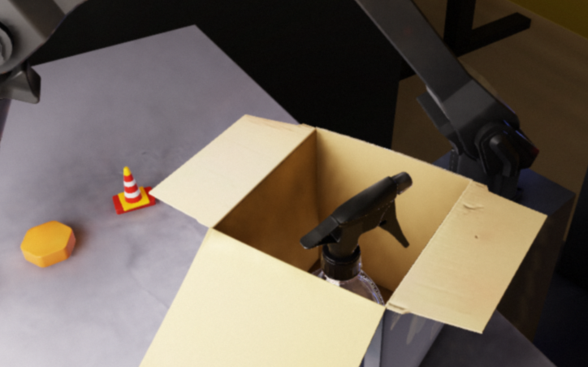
the orange block located at (43, 244) camera range - 69.7 centimetres.
depth to the red block located at (115, 200) - 75.7 centimetres.
nearer item, point (414, 182) vs point (159, 136) - Point (414, 182).
the toy traffic cone located at (139, 195)-point (378, 184) closer to camera - Point (378, 184).
farther object (point (147, 260) | point (205, 282)) - Point (147, 260).
